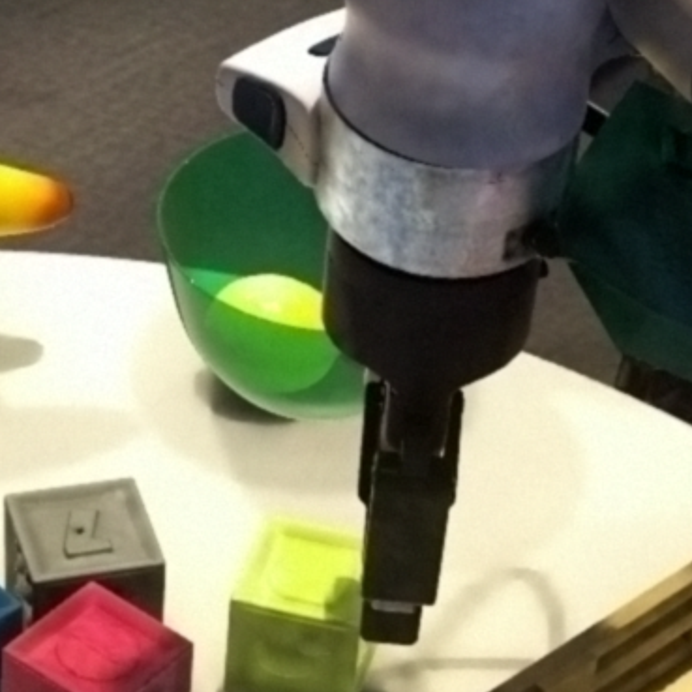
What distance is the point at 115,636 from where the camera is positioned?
128.0cm

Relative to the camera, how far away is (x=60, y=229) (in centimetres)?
275.9

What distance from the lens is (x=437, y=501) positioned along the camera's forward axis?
1120 millimetres

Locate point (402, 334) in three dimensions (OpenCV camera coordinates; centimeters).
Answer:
(1.9, -0.4, 111.8)

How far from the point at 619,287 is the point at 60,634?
0.307 metres

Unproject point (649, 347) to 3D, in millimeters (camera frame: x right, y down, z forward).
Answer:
(101, 1, 1089)

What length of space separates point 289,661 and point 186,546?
10.5cm

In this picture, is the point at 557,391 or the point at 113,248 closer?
the point at 557,391

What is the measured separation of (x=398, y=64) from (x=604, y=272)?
4.26 inches

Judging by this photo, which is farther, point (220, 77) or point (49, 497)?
point (49, 497)

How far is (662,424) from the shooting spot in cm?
148.4

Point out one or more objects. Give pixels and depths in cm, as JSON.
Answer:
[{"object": "yellow-green cube", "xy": [310, 606], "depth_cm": 130.3}, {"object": "pink cube", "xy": [109, 674], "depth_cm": 126.4}]

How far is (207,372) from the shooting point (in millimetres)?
1487

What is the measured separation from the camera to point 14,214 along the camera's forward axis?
142.2 centimetres

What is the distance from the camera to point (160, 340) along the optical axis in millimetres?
1502

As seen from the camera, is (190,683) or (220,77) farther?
(190,683)

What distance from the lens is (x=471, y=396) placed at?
1.488 meters

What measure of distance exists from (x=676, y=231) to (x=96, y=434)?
1.327 ft
